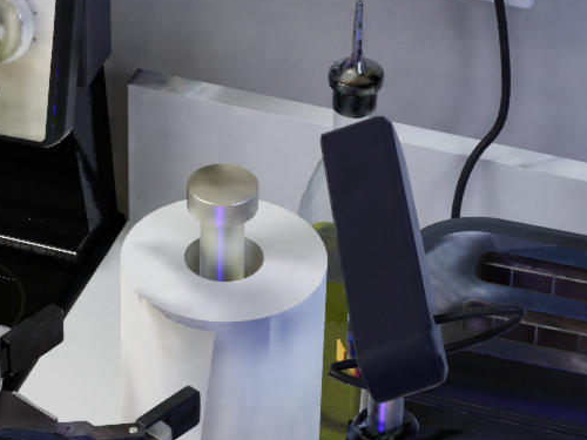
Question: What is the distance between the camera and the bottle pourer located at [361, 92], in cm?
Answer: 170

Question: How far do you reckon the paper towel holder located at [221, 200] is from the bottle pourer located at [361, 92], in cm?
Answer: 25

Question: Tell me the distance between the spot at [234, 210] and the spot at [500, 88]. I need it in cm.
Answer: 47

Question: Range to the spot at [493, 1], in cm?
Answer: 186

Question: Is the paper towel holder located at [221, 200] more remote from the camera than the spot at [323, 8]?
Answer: No

